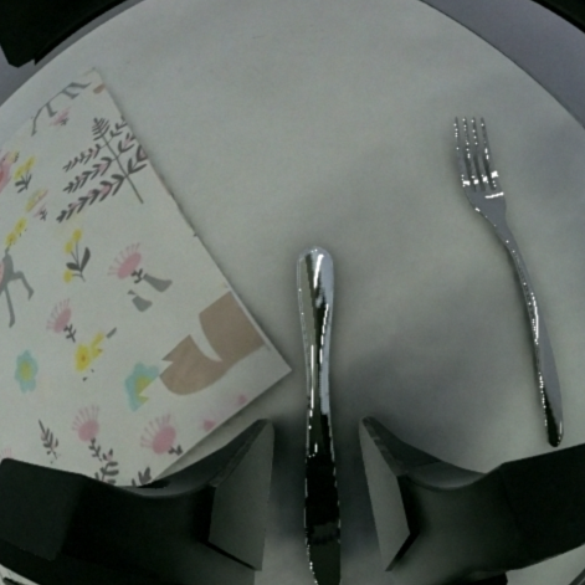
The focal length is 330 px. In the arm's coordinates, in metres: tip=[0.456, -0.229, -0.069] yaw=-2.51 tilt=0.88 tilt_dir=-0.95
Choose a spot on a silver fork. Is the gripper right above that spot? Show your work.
Silver fork: pixel (547, 373)
Where the gripper would land: (314, 413)
Offset right in the image ~ 0.119 m
Offset up in the image ~ 0.009 m
Image right, in the arm's axes = (cos(yaw), sin(yaw)) = (cos(-2.51), sin(-2.51)) = (-0.807, -0.590)
Image up, in the arm's axes = (-sin(yaw), cos(yaw)) = (0.590, -0.807)
Move = offset right * image right + offset up * image up = 0.119 * (-0.807, -0.590) + 0.009 * (0.590, -0.807) = (-0.091, -0.077) m
Target = tip + move = (0.456, -0.229) + (-0.091, -0.077) = (0.365, -0.306) m
Distance to move = sqrt((-0.091)**2 + (-0.077)**2) = 0.119 m
Lined up (within 0.02 m)? 0.119 >= 0.02, so no
